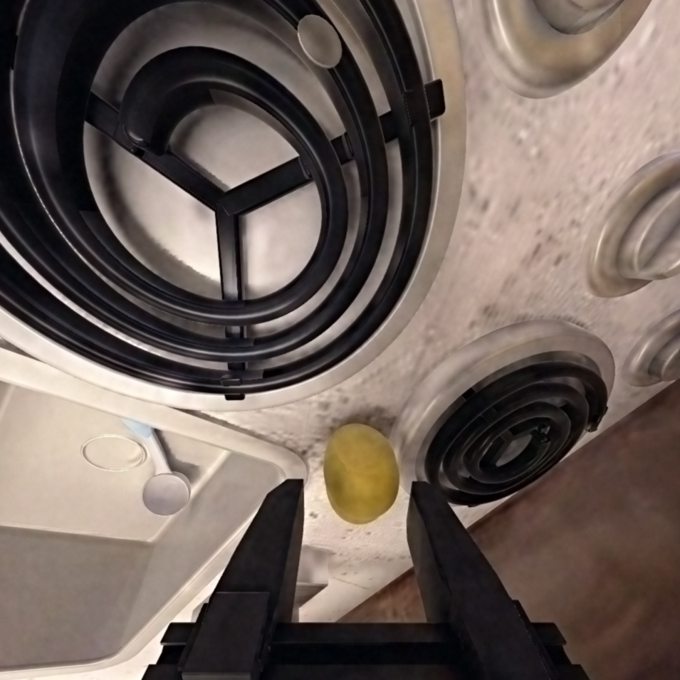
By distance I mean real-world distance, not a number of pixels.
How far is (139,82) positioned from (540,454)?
0.655 feet

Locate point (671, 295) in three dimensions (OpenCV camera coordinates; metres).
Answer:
(0.174, -0.023, 0.115)

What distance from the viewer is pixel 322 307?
0.209 feet

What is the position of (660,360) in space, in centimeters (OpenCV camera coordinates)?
(18.2, 1.2, 12.4)

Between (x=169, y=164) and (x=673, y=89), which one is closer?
(x=169, y=164)

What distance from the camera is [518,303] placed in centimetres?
9.8

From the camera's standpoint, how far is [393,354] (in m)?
0.097

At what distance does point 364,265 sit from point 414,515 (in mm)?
89

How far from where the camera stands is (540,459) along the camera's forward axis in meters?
0.128

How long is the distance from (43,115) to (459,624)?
13.1 centimetres

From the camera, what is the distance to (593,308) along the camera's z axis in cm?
10.8

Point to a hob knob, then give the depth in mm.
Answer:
[669,248], 82 mm

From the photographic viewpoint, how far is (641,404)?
158mm

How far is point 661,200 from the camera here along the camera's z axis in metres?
0.079

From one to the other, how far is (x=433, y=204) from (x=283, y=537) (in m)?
0.109

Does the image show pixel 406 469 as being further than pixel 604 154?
Yes

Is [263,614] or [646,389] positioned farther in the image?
[646,389]

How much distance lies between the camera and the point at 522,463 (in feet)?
0.417
